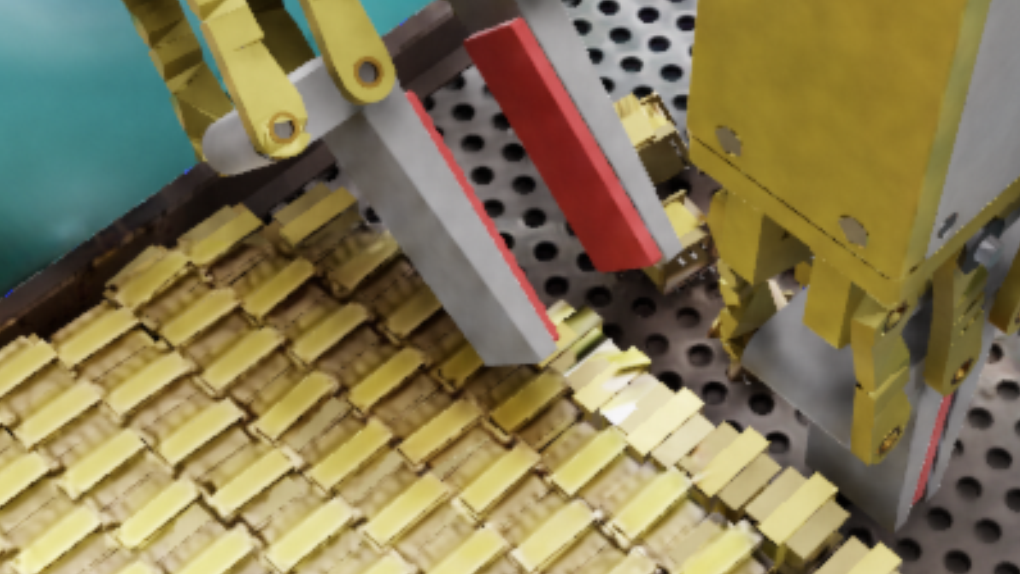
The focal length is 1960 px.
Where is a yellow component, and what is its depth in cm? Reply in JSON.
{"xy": [144, 293], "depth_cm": 41.3}
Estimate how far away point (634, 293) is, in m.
0.431
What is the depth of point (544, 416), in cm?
39.5
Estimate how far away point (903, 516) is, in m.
0.387
